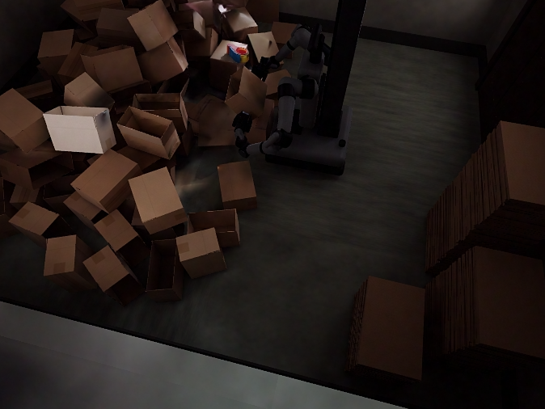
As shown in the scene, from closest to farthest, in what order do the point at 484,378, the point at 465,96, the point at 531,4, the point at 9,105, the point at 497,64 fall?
1. the point at 484,378
2. the point at 9,105
3. the point at 531,4
4. the point at 497,64
5. the point at 465,96

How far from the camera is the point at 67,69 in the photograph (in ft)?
6.548

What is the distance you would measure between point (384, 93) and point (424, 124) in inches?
15.02

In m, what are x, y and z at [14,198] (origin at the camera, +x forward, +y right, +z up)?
(1.885, -1.353, 0.032)

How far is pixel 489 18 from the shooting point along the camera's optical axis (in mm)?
2530

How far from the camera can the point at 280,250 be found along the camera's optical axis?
1.948 metres

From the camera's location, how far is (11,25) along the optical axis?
240.1 centimetres

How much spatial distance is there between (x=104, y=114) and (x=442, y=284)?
1.816 metres

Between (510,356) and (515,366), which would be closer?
(510,356)

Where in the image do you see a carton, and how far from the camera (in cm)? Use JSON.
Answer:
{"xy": [166, 201], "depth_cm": 165.4}

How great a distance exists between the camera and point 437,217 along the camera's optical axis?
1.878 meters

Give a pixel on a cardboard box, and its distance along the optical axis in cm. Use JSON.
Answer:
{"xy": [81, 129], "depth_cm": 173.0}

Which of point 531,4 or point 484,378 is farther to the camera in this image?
point 531,4

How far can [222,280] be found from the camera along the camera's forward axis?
6.109ft

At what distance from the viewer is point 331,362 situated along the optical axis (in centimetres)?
166.0

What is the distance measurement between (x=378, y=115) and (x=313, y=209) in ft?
2.995

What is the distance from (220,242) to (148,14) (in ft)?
4.320

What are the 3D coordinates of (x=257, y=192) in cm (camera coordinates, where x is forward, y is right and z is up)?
(213.6, -9.0, 7.1)

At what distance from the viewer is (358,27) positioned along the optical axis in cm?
152.7
